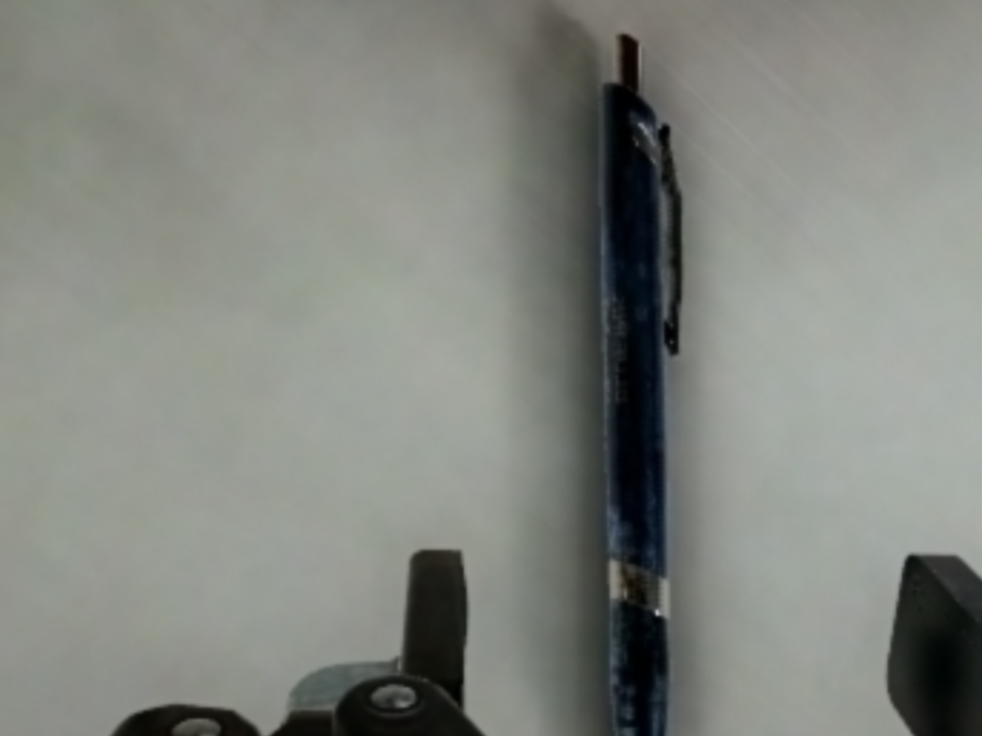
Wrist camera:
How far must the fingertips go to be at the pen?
~3.9 cm
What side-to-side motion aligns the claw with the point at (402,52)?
Left by 3.9 cm
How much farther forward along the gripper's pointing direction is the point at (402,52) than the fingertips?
~8.9 cm
